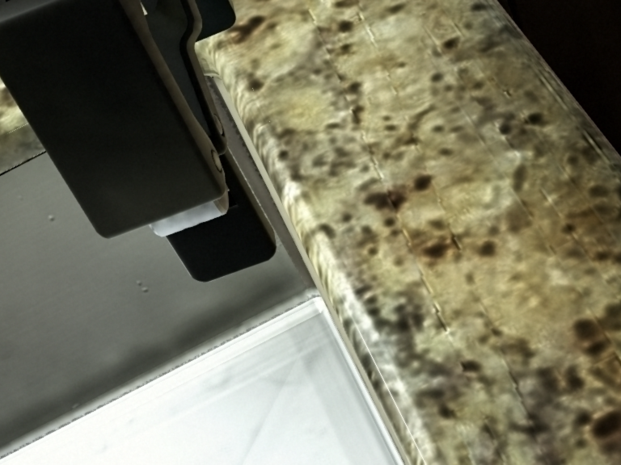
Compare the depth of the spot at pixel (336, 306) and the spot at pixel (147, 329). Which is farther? Of the spot at pixel (336, 306) and the spot at pixel (147, 329), the more remote from the camera is the spot at pixel (147, 329).
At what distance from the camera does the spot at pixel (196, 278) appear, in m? The spot at pixel (196, 278) appears at a camera distance of 0.344 meters.
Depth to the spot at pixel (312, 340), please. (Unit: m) Measured from the camera, the spot at pixel (312, 340) is 0.613 meters away.
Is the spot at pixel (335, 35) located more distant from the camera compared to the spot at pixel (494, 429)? yep
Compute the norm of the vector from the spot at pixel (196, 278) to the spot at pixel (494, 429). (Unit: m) The real-world distance between the spot at pixel (196, 278) and the spot at pixel (494, 429) is approximately 0.086 meters.
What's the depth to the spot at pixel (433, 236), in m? The camera is separated from the spot at pixel (433, 236) by 0.416 meters.
